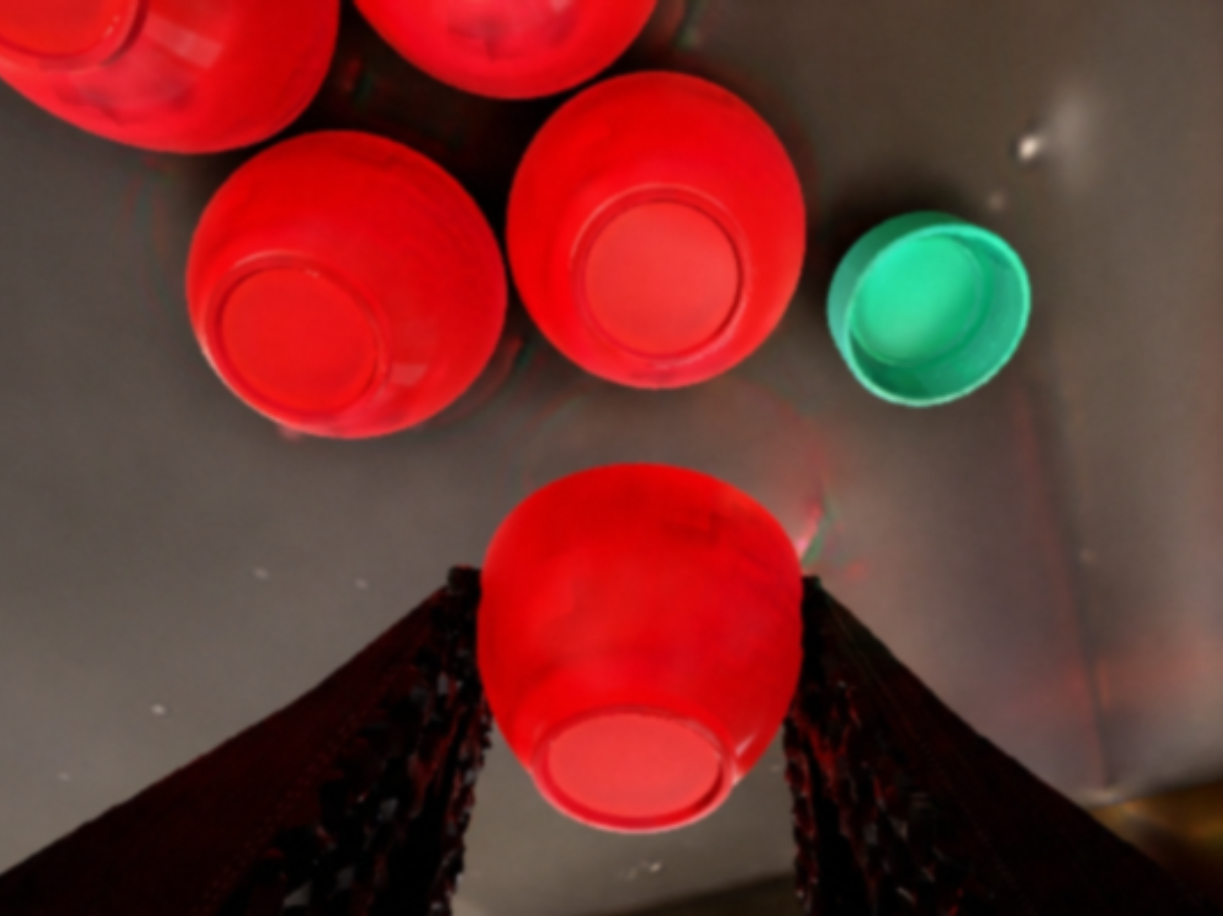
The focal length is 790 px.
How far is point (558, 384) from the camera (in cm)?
12.3
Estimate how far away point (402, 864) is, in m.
0.08
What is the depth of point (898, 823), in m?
0.06
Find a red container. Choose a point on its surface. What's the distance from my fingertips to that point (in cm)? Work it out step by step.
Where the fingertips would meet: at (641, 613), depth ≈ 10.3 cm
Red container: at (588, 646), depth ≈ 7.7 cm
Ahead = object depth − fingertip depth = 7.7 − 10.3 = -2.6 cm
Right of the fingertips ≈ -0.5 cm
Down from the fingertips ≈ -0.2 cm
Distance = √(ahead² + right² + down²) = √((-2.6)² + (-0.5)² + (-0.2)²) = 2.7 cm
